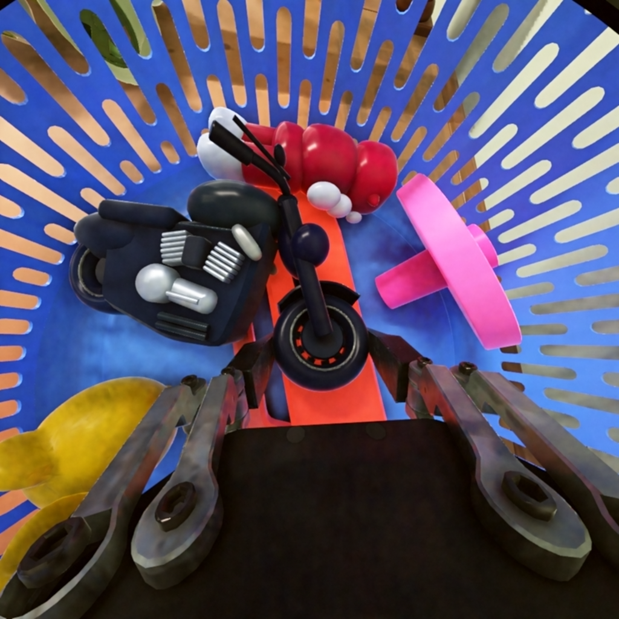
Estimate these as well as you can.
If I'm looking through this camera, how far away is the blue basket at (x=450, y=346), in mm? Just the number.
192
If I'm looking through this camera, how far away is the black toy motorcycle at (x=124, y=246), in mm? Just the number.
114
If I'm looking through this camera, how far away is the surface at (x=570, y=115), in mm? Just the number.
180
